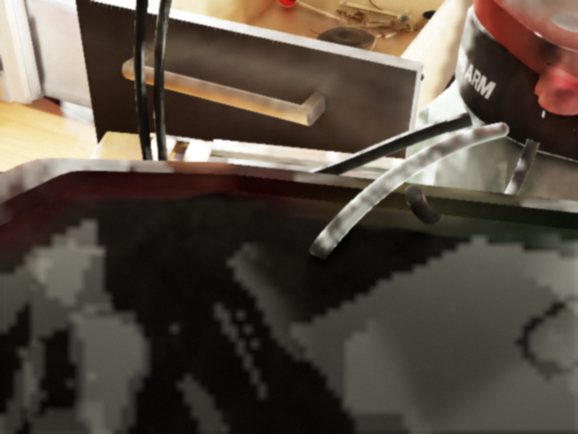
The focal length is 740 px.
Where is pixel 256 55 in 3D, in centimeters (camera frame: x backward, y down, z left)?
(-59.7, -13.1, 2.7)

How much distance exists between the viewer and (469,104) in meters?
0.356

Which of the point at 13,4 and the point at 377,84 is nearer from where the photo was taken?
the point at 377,84

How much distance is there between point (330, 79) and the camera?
57.9 cm

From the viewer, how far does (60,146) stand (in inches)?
81.28

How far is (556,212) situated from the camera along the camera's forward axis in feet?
0.816

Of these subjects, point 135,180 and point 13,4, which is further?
point 13,4

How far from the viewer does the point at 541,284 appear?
22.6 centimetres

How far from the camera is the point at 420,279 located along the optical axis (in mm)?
225

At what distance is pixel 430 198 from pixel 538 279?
46mm

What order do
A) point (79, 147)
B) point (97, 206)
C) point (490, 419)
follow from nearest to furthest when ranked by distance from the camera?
point (490, 419) < point (97, 206) < point (79, 147)

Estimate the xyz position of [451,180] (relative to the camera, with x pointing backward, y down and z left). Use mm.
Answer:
(-361, -18, -79)

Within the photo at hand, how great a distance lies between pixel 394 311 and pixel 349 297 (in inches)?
0.53

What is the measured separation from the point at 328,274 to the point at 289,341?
0.032 metres

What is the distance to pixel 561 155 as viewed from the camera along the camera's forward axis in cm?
32.4

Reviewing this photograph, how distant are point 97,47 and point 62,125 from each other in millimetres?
1573

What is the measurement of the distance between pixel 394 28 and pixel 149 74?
0.388 m

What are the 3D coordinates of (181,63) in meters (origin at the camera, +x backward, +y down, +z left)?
(-0.633, -0.132, 0.092)

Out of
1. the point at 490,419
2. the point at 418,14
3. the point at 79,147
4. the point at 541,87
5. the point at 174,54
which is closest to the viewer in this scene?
the point at 490,419

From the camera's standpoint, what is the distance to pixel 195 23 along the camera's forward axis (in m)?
0.605

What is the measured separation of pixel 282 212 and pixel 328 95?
1.152 feet

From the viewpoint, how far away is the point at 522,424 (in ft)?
0.597

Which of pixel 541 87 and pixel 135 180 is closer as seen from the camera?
pixel 135 180
